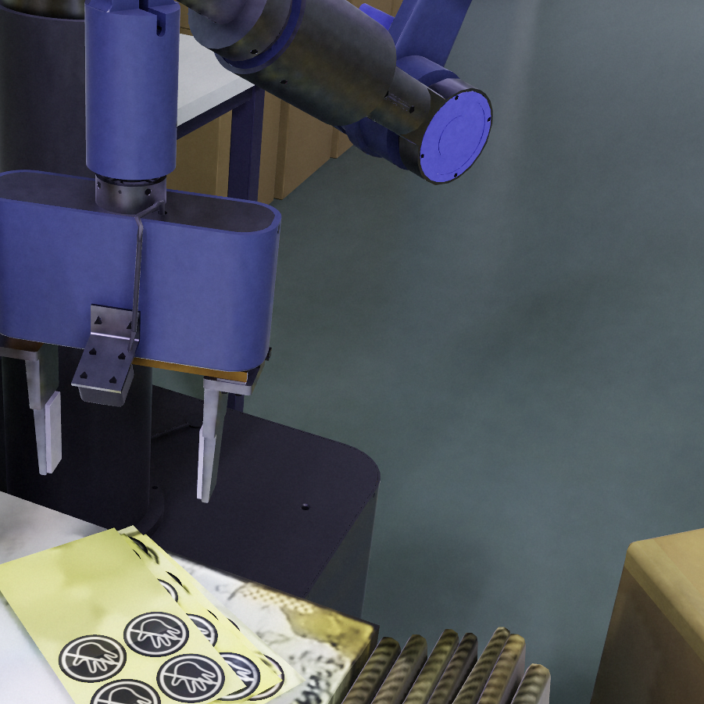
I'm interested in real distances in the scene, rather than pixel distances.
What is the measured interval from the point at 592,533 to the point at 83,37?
55.20 inches

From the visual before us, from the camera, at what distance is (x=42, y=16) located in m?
1.040

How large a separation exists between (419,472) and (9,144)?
50.80 inches

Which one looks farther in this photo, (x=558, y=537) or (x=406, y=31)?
(x=558, y=537)

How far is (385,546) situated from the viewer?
2.040 metres

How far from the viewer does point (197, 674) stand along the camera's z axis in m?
0.706

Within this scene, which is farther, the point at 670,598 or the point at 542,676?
the point at 670,598

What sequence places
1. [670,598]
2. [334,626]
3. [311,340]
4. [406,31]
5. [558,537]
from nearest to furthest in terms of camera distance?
[334,626], [406,31], [670,598], [558,537], [311,340]

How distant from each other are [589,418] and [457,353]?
340mm

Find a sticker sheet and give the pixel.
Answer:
[195,595]

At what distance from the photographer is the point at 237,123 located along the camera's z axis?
1.958 metres

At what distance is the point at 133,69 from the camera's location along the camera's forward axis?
582 millimetres

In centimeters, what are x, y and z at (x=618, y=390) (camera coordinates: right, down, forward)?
(56.6, 8.1, 259.5)

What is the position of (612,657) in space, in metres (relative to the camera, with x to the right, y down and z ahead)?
(0.261, 0.306, 1.227)

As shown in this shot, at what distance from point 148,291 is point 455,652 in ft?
0.982

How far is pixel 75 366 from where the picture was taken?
1.200 meters

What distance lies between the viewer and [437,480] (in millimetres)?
2229

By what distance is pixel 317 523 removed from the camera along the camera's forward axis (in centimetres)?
140.4
